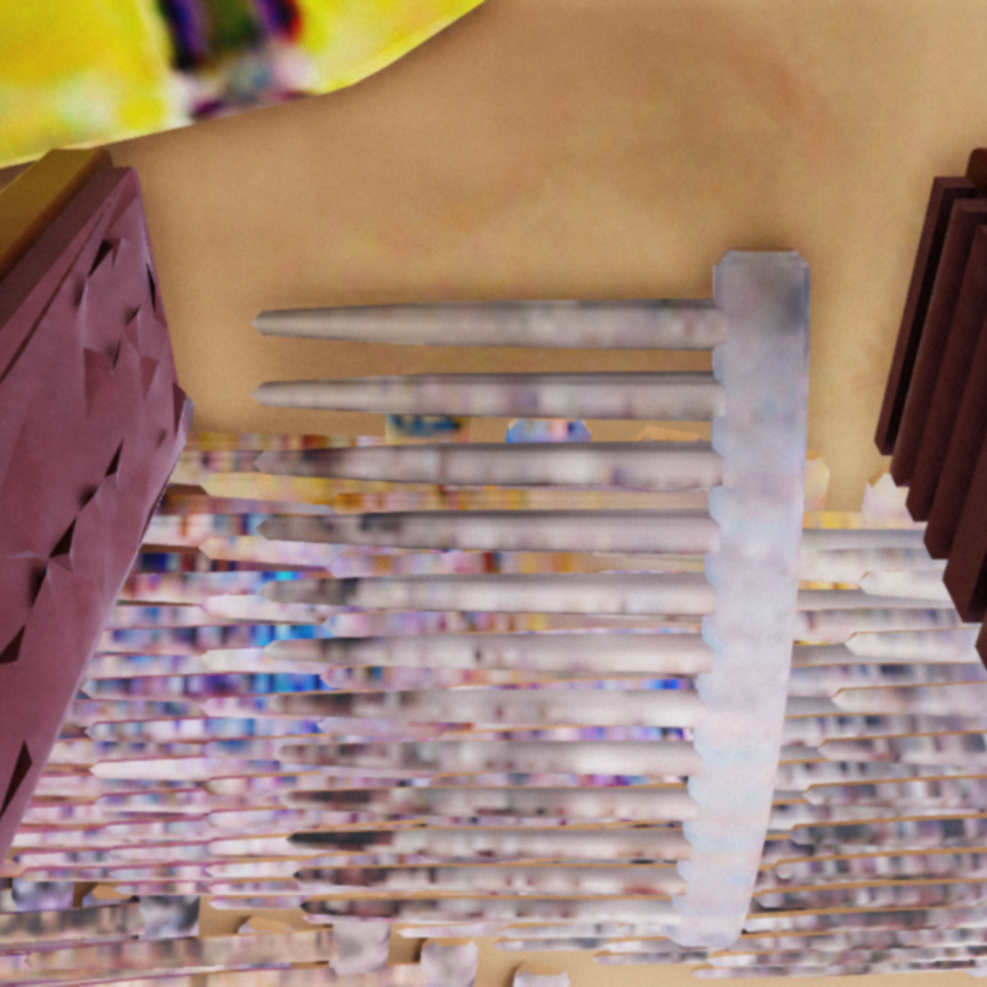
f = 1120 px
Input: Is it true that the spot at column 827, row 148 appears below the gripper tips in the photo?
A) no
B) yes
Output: A
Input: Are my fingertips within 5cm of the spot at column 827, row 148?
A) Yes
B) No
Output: A
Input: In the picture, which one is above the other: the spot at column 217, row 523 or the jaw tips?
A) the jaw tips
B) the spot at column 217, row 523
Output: A
